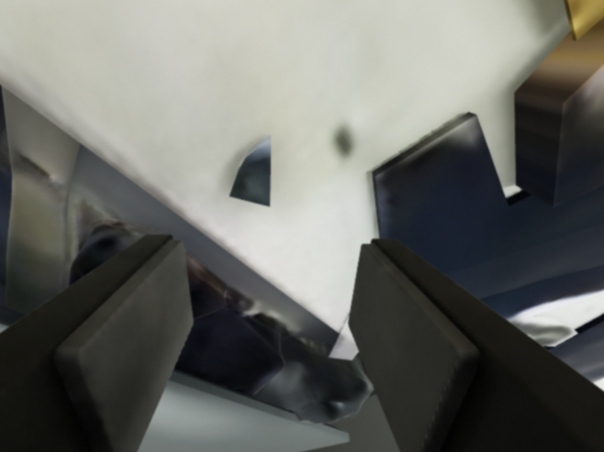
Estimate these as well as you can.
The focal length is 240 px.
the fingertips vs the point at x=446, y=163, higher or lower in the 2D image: Lower.
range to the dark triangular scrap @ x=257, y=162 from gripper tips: 54 millimetres.
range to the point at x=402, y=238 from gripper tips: 89 millimetres.
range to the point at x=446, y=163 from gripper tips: 89 millimetres.
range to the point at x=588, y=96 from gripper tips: 112 millimetres.
